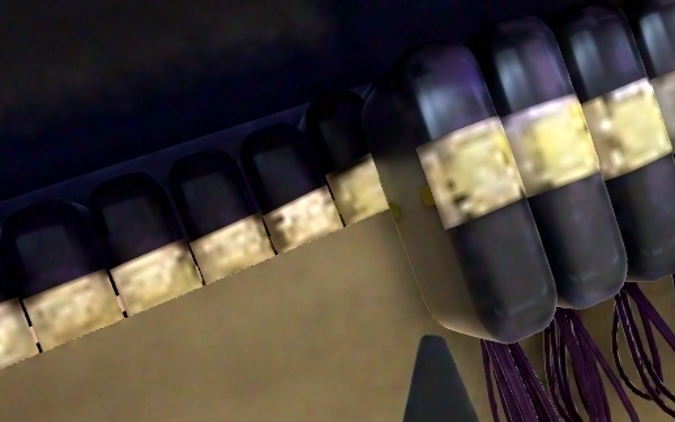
what is distance of pixel (268, 111) to the camera
Use metres.
~0.226 metres
Can you see whether pixel (170, 111) or pixel (513, 191) is farther from the camera?
pixel (170, 111)
From this vantage point, how far off is pixel (217, 94) (metres)?
~0.181 metres
please estimate depth for pixel (357, 399)
Use metres.
~0.200 metres
What's the depth to pixel (410, 251) (metres)?
~0.194 metres
For this image, determine the depth of pixel (289, 348). Use metres.
~0.198 metres
Pixel (268, 111) from pixel (289, 348), distance (metres)?
~0.089 metres
